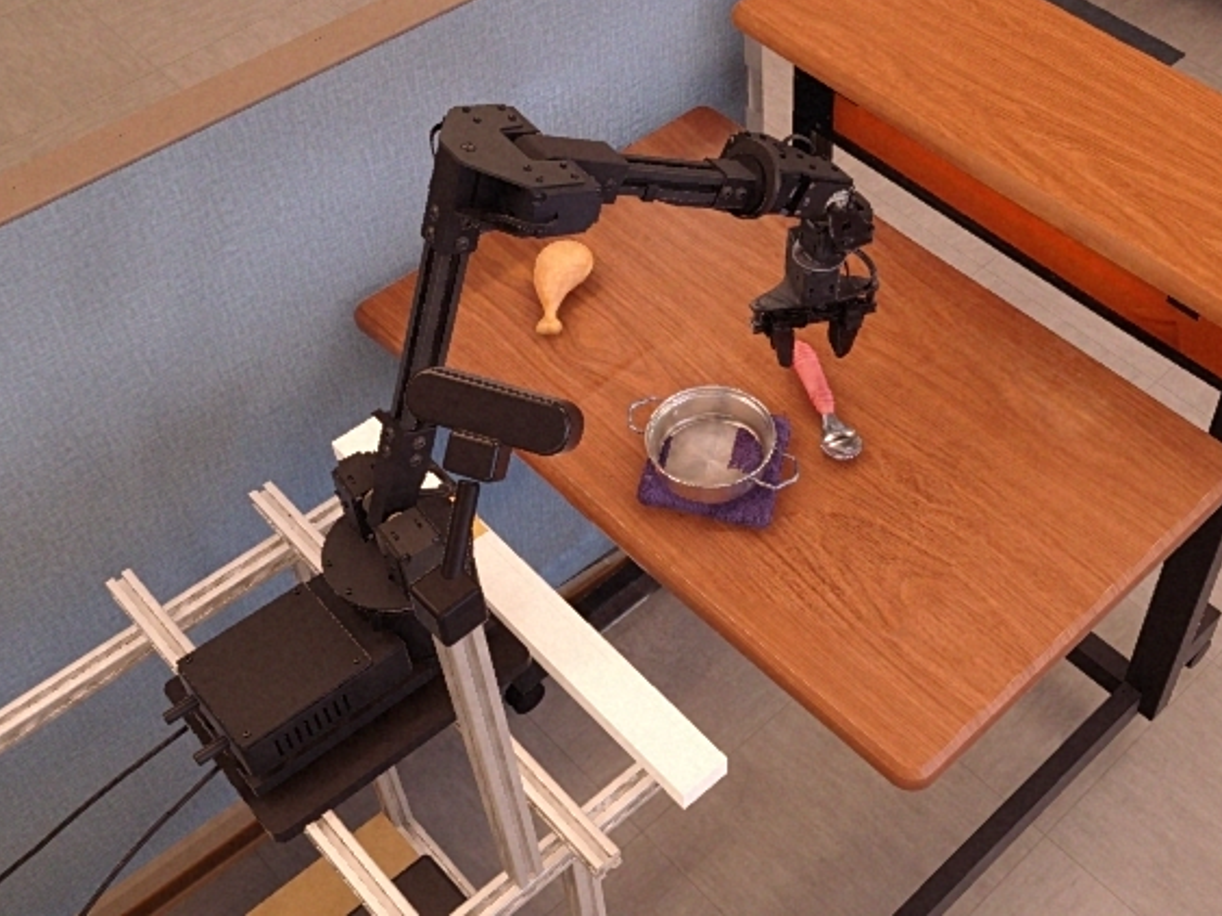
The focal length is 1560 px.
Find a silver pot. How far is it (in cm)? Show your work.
Pixel: (695, 465)
Edges: (649, 457), (774, 429)
Apparent size = sqrt((774 - 649)^2 + (457 - 429)^2) = 128 px
Real size ≈ 9.7 cm
Distance = focal length * real size / apparent size = 1560 * 9.7 / 128 = 118.2 cm
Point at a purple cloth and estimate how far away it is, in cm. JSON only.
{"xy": [650, 491], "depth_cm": 116.8}
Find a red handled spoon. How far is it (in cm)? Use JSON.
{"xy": [817, 385], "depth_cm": 123.7}
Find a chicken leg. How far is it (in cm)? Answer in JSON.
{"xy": [556, 276], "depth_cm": 130.0}
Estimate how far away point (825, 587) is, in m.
1.134
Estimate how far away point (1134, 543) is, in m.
1.162
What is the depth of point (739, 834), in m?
1.660
